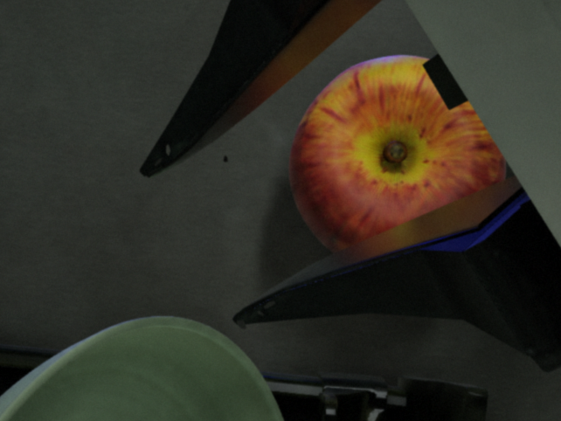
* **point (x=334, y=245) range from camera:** 44.5 cm
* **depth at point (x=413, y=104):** 43.1 cm
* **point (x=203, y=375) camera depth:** 41.5 cm
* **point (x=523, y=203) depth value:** 24.9 cm
